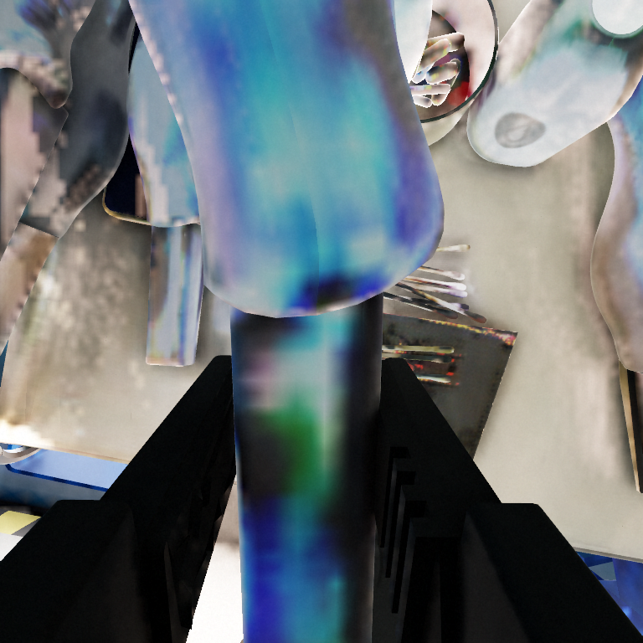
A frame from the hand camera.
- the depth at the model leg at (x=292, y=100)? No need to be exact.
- about 3 cm
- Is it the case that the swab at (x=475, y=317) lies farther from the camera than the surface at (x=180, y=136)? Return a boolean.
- true
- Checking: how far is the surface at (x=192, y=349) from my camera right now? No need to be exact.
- about 20 cm
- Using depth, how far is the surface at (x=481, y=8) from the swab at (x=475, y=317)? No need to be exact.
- about 16 cm
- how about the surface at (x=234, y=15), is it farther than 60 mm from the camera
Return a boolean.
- false
